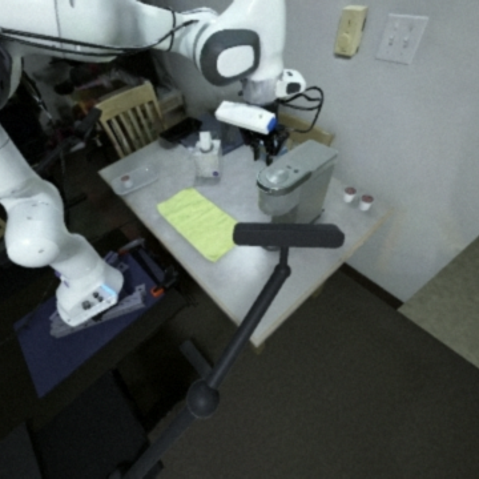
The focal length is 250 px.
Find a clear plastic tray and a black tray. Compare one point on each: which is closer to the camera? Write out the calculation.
Clear plastic tray: at (144, 174), depth ≈ 130.8 cm
Black tray: at (193, 124), depth ≈ 151.9 cm
Compare the depths: 130.8 < 151.9
Closer: clear plastic tray
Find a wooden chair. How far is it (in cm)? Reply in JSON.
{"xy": [132, 99], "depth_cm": 168.7}
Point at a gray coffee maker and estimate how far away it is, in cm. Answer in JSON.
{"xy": [285, 185], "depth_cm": 68.6}
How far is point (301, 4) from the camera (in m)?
0.942
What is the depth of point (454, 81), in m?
0.742
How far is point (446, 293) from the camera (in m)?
1.489
